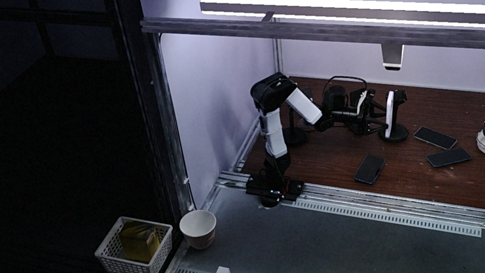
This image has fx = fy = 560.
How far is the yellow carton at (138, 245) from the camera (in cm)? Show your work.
Actual span ≈ 12.4 cm
Edge pixels: (136, 259), (142, 222)
Span in the image = √((142 - 136)² + (259 - 222)²) = 37 px
Depth = focal length × actual span / span in the image = 560 × 12.4 / 37 = 187.7 cm
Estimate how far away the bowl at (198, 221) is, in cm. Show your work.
Actual span ≈ 12.3 cm
Edge pixels: (197, 210), (197, 249)
Span in the image = 249 - 210 = 39 px
Depth = focal length × actual span / span in the image = 560 × 12.3 / 39 = 176.6 cm
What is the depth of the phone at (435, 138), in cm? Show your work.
Actual span ≈ 14.7 cm
Edge pixels: (416, 131), (453, 145)
Span in the image = √((453 - 416)² + (145 - 131)²) = 40 px
Depth = focal length × actual span / span in the image = 560 × 14.7 / 40 = 205.8 cm
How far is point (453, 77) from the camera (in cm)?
238.2
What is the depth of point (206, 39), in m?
1.827
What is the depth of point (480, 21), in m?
1.235
